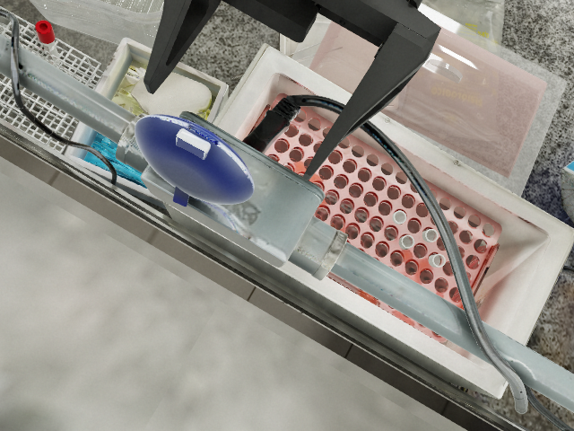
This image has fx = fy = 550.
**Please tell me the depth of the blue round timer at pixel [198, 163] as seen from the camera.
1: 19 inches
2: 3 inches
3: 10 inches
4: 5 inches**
3

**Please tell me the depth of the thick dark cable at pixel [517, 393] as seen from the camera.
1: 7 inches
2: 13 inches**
2

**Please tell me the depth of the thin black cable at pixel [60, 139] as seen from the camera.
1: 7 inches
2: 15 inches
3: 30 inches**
2

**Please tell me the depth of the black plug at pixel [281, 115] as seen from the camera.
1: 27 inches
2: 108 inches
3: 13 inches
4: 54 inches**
3

